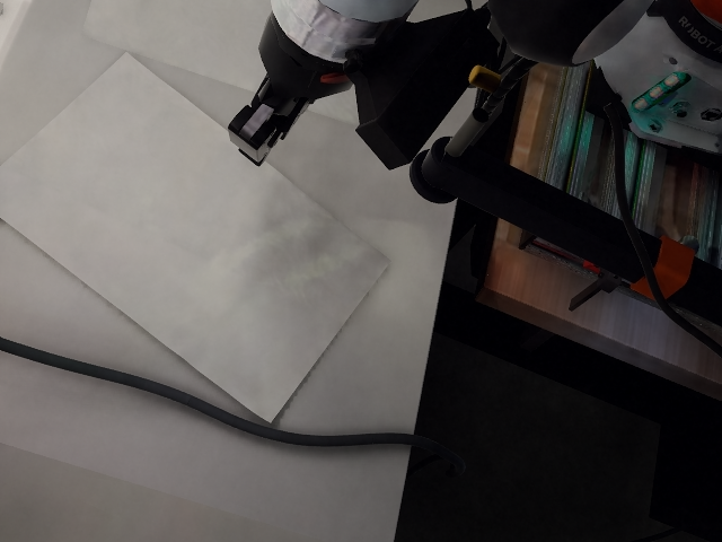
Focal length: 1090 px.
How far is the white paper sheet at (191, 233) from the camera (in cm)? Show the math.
Actual span ≈ 28.1 cm
Endpoints: (48, 123), (330, 341)
Apparent span = √((330 − 48)² + (341 − 123)²) = 356 px
Distance = focal length × actual span / apparent span = 1090 × 28.1 / 356 = 86.0 cm
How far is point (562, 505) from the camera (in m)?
1.86
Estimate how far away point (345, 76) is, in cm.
72.8
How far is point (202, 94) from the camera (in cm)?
91.7
